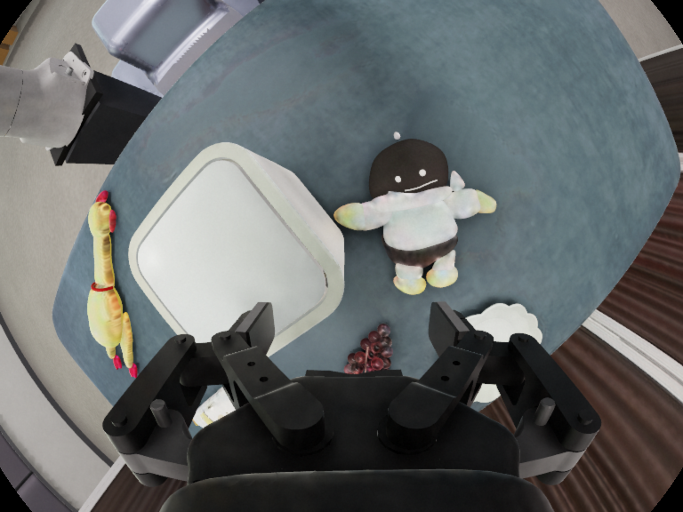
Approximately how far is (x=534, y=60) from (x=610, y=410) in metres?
0.579

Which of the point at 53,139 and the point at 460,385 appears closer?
the point at 460,385

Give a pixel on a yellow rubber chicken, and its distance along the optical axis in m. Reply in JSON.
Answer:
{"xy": [106, 316], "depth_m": 0.321}

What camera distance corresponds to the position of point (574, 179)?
294mm

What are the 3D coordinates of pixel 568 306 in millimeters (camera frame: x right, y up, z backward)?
(367, -81, -337)

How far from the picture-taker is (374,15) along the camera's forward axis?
261mm

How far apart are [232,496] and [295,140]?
1.083 feet

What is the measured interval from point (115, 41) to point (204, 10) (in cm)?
18.1

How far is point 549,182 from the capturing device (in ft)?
0.981

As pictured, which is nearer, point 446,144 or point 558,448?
point 558,448

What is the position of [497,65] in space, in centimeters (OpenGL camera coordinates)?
(20.9, 25.5, -26.7)

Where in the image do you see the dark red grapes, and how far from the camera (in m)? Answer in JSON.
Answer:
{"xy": [375, 351], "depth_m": 0.338}

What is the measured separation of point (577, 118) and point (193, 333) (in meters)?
0.546

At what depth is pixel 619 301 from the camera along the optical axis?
0.375 meters

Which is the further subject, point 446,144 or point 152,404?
point 446,144

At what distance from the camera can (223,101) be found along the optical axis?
29.5 cm

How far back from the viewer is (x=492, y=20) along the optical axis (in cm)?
24.9

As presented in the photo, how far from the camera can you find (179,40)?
0.362m

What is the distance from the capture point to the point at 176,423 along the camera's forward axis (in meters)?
0.060
